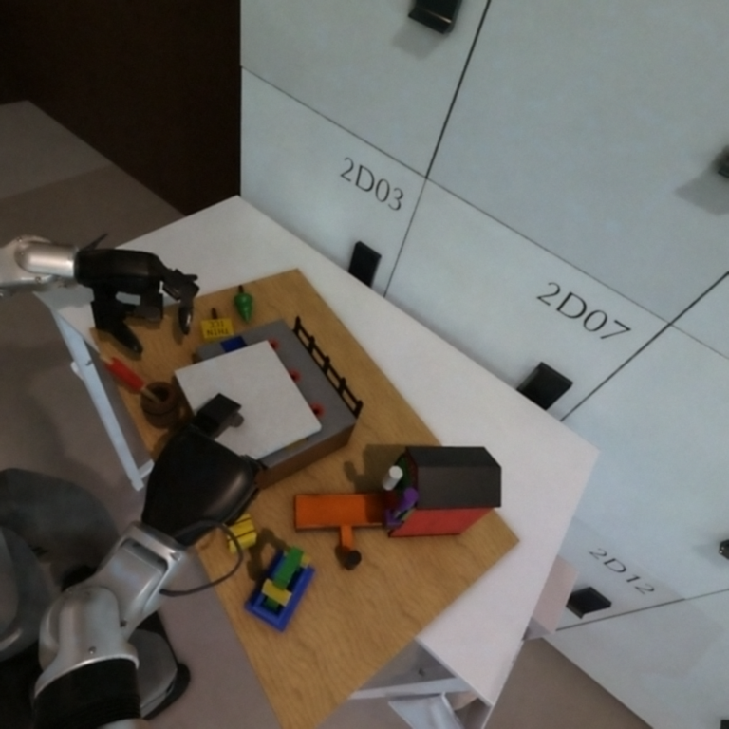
The ice house at pixel 458,470 lies at a distance from the barrel at pixel 171,412 of about 33.8 cm.
From the viewpoint of this photo, the ice house at pixel 458,470 is 46.0 cm away.
The camera sees the barrel at pixel 171,412 at a depth of 52.8 cm.
In the depth comparison of the spot at 656,105 and the spot at 155,24, the closer one is the spot at 656,105.
From the camera, the spot at 555,243 is more distant than the spot at 162,567 by 23.6 cm.
As far as I can tell, the spot at 97,46 is 165.6 cm from the camera.
The distance from the spot at 502,118 to the spot at 518,37 is 8.0 cm.
The spot at 518,37 is at a depth of 49.1 cm.
